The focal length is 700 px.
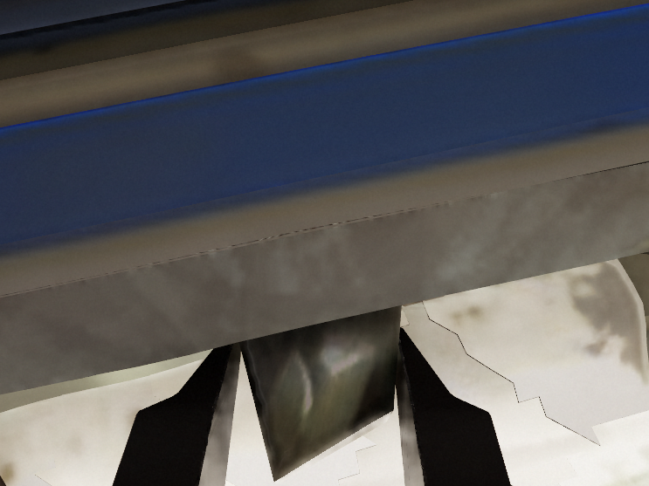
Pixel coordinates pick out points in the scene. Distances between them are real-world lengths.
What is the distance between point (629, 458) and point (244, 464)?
3.74 inches

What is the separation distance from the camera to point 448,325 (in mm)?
183

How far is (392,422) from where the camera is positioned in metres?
0.17

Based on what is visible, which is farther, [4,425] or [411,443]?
[4,425]

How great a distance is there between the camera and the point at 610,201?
9.8 cm

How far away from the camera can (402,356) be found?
132 mm

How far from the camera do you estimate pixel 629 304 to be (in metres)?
0.18

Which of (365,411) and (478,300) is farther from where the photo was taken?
(478,300)

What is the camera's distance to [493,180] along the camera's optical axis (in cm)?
8.9

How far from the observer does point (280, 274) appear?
0.10 metres

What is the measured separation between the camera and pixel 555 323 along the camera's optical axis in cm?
18.1

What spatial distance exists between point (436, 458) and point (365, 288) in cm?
2.8

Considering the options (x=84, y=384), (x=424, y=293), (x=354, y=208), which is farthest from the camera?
(x=84, y=384)

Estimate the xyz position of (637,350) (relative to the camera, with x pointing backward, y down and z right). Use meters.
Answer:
(-0.183, 0.028, 0.082)

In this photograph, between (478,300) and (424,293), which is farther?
(478,300)

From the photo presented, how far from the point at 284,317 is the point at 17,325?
0.04 meters

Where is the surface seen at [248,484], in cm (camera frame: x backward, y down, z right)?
(-17.1, 5.9, -1.8)

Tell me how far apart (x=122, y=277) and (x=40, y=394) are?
0.14m

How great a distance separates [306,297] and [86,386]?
5.06 inches

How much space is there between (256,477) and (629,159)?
0.394 feet

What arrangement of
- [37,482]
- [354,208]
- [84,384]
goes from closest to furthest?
[354,208], [37,482], [84,384]

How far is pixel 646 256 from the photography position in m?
0.23

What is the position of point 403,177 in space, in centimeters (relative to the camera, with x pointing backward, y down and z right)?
(-8.8, -0.8, 1.0)
